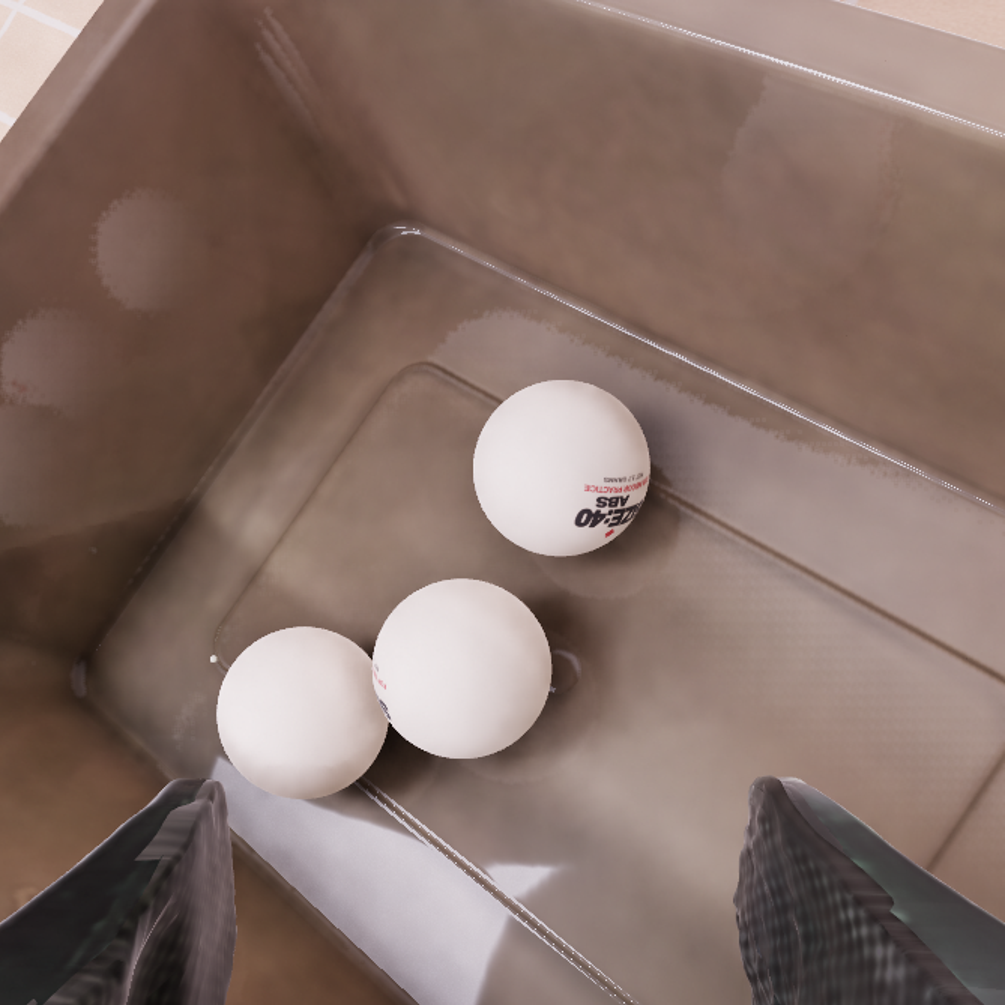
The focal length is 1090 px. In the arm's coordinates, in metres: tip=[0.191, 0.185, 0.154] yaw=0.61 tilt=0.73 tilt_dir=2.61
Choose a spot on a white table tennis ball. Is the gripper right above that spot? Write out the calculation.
White table tennis ball: at (491, 675)
Going straight down, the gripper lands at: (682, 885)
Gap right in the picture ≈ -0.031 m
Gap up in the picture ≈ 0.041 m
Picture right, in the arm's axes = (cos(yaw), sin(yaw)) = (cos(0.61), sin(0.61)) = (0.820, 0.573)
Picture up, in the arm's axes = (-sin(yaw), cos(yaw)) = (-0.573, 0.820)
Move = gap right × picture right + gap up × picture up = -0.031 × (0.820, 0.573) + 0.041 × (-0.573, 0.820) = (-0.049, 0.016) m
Goal = tip + move = (0.191, 0.185) + (-0.049, 0.016) = (0.142, 0.201) m
Length of the move = √((-0.049)² + 0.016²) = 0.052 m
Lined up (within 0.02 m)? 0.052 ≥ 0.02, so no
